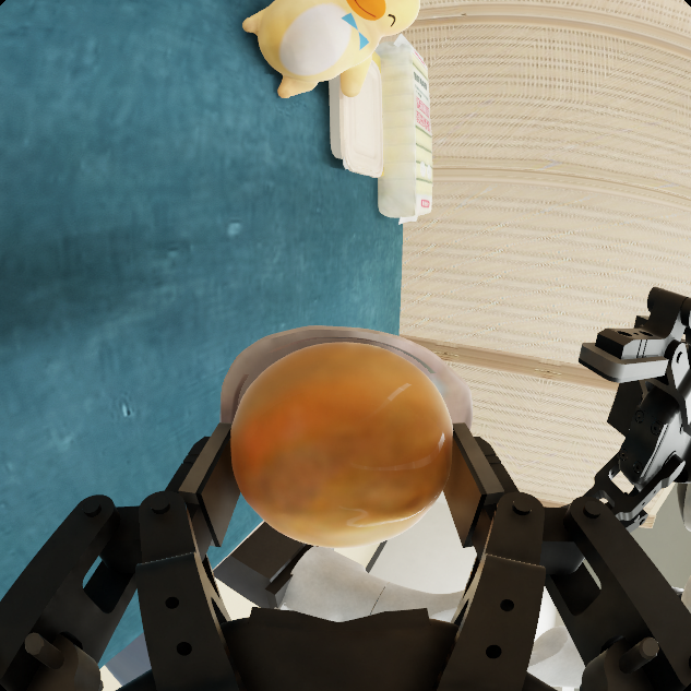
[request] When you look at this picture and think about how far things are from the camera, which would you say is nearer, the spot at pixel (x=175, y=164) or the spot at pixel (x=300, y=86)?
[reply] spot at pixel (x=175, y=164)
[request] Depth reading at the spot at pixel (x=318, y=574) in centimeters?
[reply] 43.9
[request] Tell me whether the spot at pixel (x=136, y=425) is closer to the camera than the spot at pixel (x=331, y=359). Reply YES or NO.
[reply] NO
